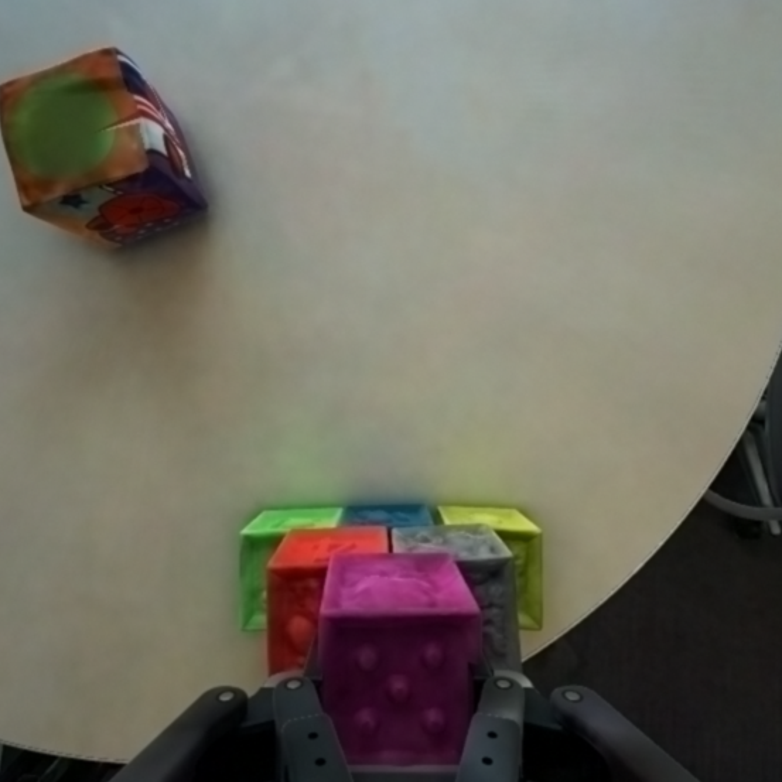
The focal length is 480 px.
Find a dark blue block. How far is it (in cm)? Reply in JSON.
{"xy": [389, 519], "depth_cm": 28.8}
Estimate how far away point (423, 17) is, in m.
0.355
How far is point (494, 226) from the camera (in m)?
0.339
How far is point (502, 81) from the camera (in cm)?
35.0
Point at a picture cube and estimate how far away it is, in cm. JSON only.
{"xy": [69, 112], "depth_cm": 26.4}
